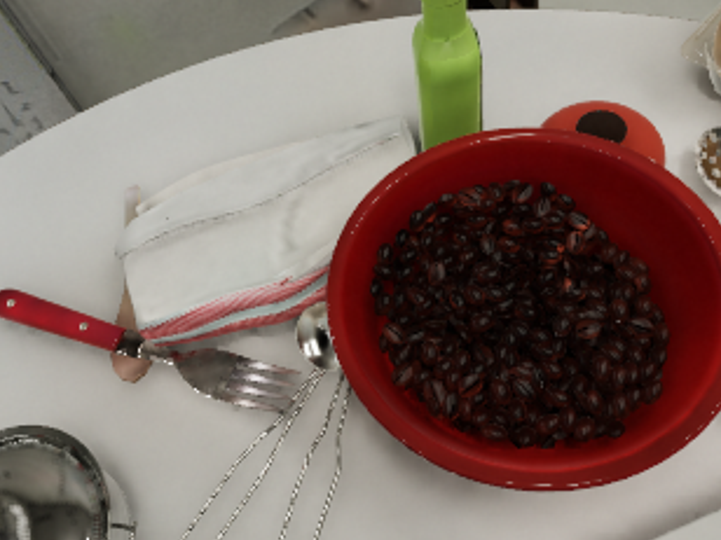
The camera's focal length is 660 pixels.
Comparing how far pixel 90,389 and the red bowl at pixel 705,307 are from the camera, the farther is pixel 90,389.
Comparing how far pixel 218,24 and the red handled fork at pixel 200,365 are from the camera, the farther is pixel 218,24.
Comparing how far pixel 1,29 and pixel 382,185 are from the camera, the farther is pixel 1,29.
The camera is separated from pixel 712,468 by two hundred seventy-seven millimetres.
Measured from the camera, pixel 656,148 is three hundred seventeen millimetres away.
